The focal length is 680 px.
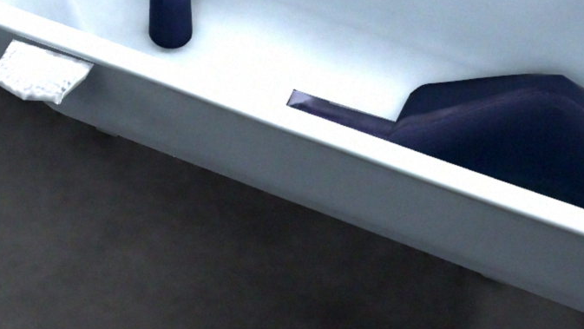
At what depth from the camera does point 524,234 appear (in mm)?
580

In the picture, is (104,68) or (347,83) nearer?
(104,68)

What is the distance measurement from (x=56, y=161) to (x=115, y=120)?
62.5 centimetres

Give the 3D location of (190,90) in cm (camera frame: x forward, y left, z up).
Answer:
(55.7, 8.4, 6.1)

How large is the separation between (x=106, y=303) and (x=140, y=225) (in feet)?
0.51

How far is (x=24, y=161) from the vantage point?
4.076ft

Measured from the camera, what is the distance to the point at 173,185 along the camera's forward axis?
126.0 cm

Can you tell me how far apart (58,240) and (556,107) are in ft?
2.75

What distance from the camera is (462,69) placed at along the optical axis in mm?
810

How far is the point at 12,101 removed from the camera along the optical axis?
4.318 feet

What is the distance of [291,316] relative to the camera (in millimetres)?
1149

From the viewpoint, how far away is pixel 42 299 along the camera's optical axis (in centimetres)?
110.0

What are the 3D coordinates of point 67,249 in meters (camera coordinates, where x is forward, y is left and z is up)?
(1.157, 0.390, -0.148)

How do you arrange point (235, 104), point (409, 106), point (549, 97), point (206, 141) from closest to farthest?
point (235, 104)
point (206, 141)
point (549, 97)
point (409, 106)

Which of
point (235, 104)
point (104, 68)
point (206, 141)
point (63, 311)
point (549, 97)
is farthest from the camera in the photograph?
point (63, 311)

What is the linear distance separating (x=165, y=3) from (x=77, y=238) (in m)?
0.55

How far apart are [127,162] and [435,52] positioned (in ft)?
2.23

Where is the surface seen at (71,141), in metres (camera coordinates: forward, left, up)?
(1.282, 0.424, 0.043)

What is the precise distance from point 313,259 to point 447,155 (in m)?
0.55

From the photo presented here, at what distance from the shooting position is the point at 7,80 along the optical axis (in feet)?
1.82

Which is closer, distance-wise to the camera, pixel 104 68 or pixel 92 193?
pixel 104 68

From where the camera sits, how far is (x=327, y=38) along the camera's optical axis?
2.732 feet

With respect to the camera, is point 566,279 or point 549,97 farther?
point 549,97
